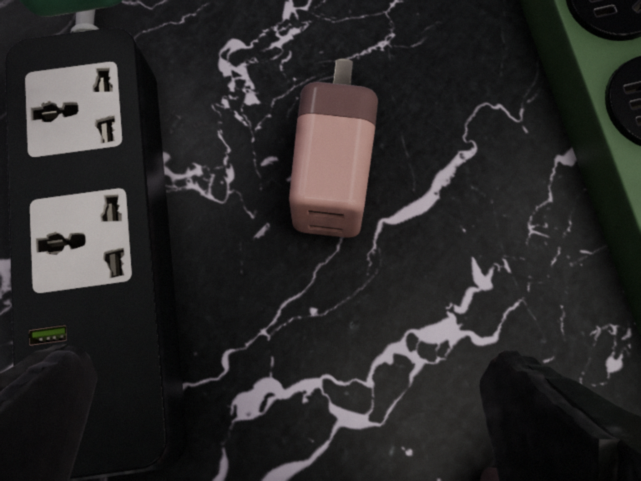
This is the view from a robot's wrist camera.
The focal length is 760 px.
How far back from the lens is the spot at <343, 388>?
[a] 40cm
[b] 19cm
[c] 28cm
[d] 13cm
[c] 28cm
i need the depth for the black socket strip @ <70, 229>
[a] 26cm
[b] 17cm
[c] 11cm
[a] 26cm
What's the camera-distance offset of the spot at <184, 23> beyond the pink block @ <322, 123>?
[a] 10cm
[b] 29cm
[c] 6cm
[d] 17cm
[c] 6cm
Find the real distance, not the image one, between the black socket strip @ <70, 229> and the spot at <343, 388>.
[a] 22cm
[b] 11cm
[b] 11cm
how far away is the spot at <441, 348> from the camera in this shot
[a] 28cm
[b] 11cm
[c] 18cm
[a] 28cm
